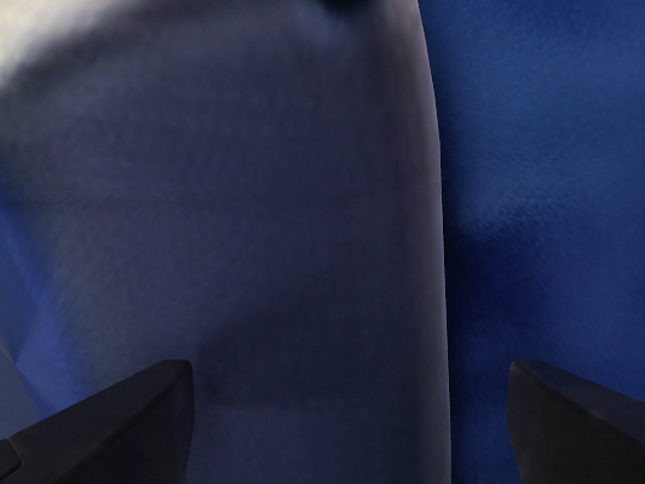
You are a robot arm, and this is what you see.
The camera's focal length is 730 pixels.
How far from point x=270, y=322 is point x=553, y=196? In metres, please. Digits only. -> 0.053
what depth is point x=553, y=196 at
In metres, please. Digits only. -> 0.123
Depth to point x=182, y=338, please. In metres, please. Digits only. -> 0.108
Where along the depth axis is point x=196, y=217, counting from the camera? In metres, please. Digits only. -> 0.100
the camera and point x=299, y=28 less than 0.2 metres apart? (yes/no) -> yes
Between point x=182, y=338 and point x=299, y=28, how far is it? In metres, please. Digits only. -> 0.049
